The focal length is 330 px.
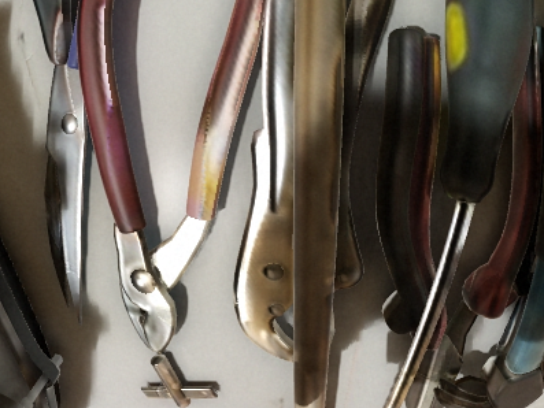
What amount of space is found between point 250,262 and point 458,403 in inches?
4.93

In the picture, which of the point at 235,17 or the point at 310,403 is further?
the point at 310,403

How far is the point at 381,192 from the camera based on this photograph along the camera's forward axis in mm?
108

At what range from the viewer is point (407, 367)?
0.119 metres

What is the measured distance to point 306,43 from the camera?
0.284 ft

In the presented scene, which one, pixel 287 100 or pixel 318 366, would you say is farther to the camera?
pixel 318 366

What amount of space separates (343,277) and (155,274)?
78mm

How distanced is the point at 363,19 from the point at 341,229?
0.074m

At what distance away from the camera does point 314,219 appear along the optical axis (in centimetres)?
10.2

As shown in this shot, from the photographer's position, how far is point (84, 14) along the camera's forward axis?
0.299ft

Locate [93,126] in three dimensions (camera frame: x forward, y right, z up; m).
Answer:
(0.108, -0.066, 0.030)

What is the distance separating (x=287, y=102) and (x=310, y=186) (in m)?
0.029

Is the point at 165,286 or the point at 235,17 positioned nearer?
the point at 235,17

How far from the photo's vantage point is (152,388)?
0.164 m

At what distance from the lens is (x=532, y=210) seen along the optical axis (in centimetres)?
10.0

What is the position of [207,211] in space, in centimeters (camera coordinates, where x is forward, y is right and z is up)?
(11.9, -2.3, -0.3)

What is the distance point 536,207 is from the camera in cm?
10.0
